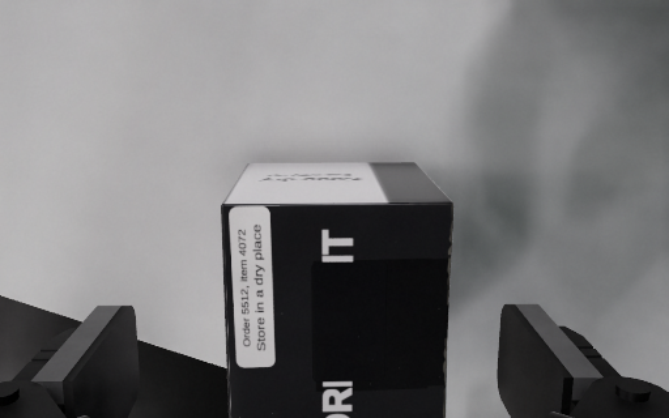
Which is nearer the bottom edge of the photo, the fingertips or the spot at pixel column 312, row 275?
The fingertips are closer to the bottom edge than the spot at pixel column 312, row 275.
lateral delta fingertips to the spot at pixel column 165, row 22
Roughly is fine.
Should be 4 cm left.
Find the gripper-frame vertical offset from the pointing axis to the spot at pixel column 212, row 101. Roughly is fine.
You need 5 cm up.
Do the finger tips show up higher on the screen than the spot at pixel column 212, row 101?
No.
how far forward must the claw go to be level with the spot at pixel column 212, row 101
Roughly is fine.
4 cm along the approach axis.
